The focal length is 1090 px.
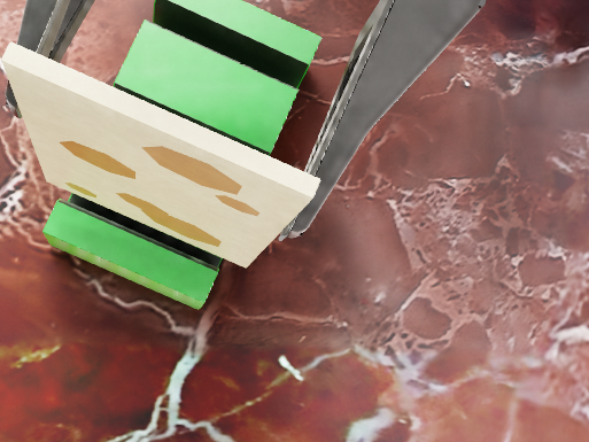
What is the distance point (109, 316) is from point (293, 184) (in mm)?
199

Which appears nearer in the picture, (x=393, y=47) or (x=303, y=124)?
(x=393, y=47)

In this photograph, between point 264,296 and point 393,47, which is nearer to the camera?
point 393,47

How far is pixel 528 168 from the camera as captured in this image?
0.461 m

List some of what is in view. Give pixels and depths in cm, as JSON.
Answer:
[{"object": "spotted board", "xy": [136, 140], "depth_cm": 26.2}]

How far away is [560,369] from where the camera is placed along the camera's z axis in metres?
0.449

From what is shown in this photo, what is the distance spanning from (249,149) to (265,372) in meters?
0.201

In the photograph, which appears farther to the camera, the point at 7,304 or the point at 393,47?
the point at 7,304

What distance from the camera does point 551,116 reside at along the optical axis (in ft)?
1.528

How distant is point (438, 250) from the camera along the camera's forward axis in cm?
44.9

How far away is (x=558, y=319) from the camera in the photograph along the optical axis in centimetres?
45.2

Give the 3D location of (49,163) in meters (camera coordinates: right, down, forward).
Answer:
(-0.077, -0.018, 0.340)

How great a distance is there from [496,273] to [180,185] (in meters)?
0.200

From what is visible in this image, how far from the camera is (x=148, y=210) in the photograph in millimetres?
350

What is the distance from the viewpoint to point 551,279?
454 millimetres

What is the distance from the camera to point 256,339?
43.3 centimetres

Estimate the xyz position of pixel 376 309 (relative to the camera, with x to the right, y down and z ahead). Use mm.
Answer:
(33, 36, 442)

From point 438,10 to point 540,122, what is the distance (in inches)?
7.86
